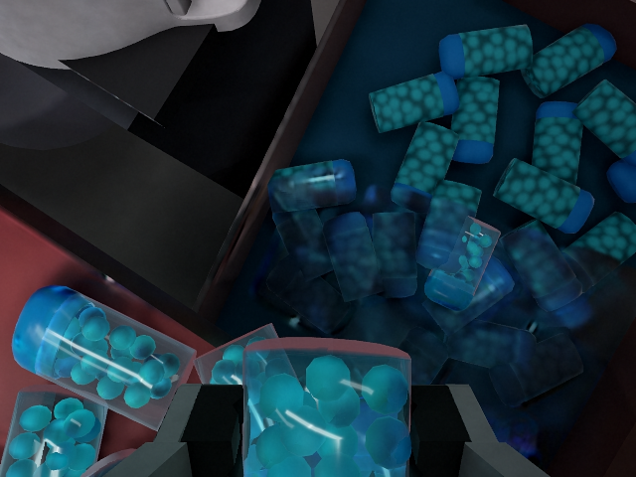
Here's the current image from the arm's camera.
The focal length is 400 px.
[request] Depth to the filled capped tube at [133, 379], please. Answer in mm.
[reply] The depth is 151 millimeters.
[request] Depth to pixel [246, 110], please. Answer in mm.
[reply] The depth is 282 millimeters.
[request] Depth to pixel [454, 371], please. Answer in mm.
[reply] The depth is 340 millimeters.
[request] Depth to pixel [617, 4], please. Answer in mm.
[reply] The depth is 296 millimeters.
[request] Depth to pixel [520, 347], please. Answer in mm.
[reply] The depth is 317 millimeters.
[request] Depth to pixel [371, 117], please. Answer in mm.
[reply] The depth is 356 millimeters.
